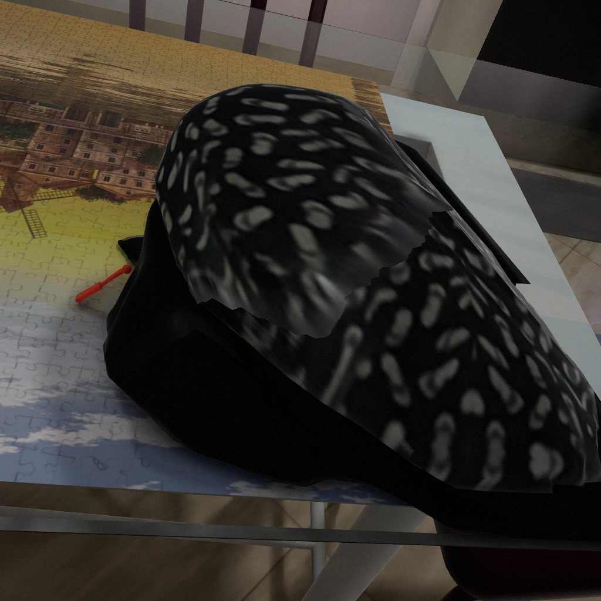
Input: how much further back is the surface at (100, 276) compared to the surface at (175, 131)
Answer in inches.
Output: 2.1 inches
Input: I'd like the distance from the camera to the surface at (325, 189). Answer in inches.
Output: 12.1 inches
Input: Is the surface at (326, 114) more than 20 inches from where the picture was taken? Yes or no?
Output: No
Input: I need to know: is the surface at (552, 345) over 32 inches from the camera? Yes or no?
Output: No
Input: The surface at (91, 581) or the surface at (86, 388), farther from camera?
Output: The surface at (91, 581)
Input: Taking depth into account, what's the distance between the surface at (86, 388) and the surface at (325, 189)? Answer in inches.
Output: 7.1 inches
